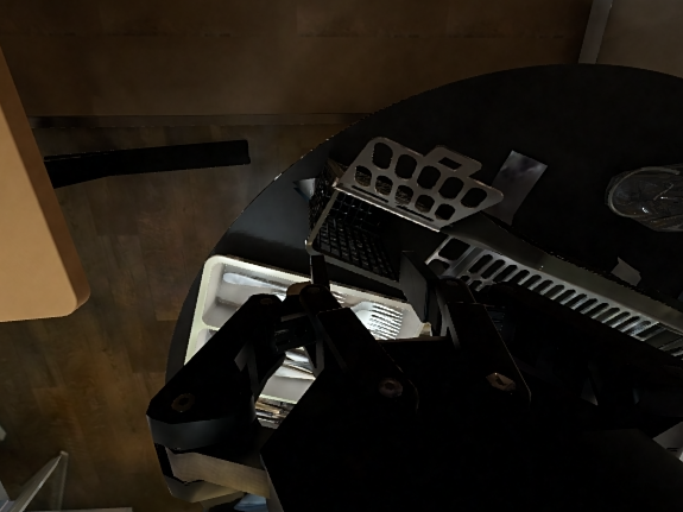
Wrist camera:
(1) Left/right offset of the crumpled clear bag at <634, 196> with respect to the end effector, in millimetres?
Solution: 364 millimetres to the right
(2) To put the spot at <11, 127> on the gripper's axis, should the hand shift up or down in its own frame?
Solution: Up
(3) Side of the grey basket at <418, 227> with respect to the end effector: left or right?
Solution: Right
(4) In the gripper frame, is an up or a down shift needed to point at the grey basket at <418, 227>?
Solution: Down
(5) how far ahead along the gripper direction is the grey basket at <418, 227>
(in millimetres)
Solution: 125 millimetres
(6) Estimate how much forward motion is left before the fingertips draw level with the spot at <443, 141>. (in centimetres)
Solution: 22 centimetres
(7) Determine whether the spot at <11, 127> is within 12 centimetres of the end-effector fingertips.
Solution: No
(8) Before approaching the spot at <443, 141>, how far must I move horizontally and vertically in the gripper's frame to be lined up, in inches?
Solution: 5 inches to the right, then 2 inches up
